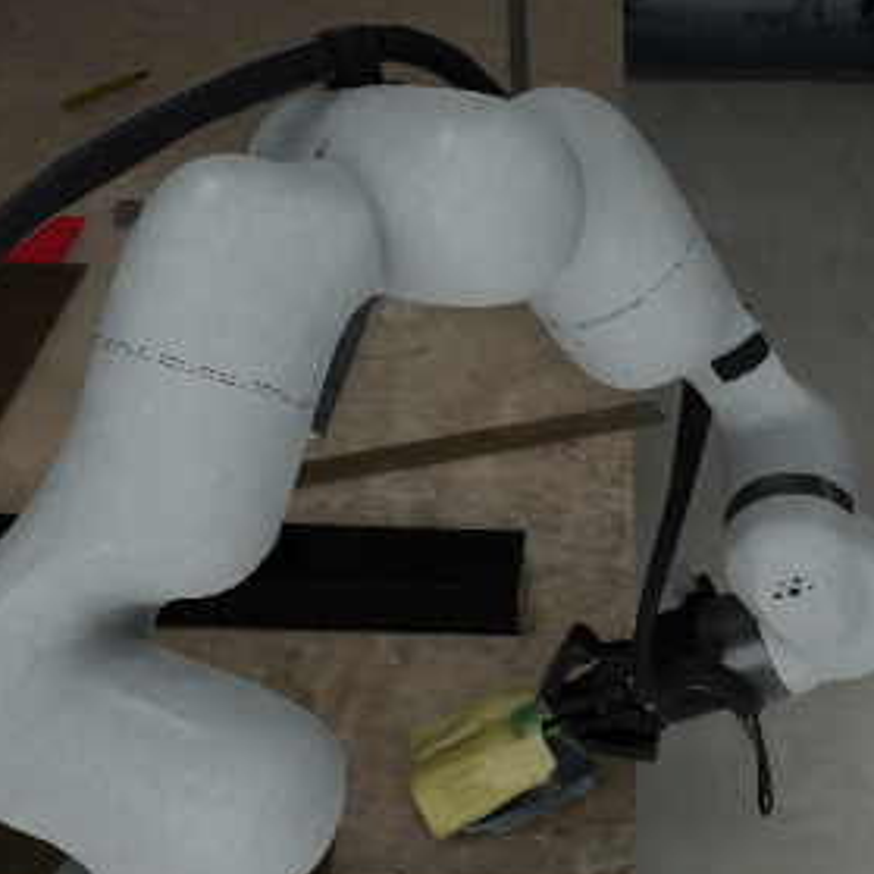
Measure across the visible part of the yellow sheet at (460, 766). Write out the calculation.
Physical size ≈ 11.3 cm
Endpoints: (414, 792), (541, 723)
Size in pixels = √((541 − 414)² + (792 − 723)²) = 145 px
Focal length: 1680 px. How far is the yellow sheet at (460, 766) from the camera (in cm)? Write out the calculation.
Depth = focal length × physical size / size in pixels = 1680 × 11.3 / 145 = 130.9 cm
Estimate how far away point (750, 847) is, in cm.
238.9
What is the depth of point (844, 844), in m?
2.402
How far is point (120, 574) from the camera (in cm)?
80.5
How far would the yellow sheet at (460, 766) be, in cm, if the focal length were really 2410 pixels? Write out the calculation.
Depth = focal length × physical size / size in pixels = 2410 × 11.3 / 145 = 187.8 cm
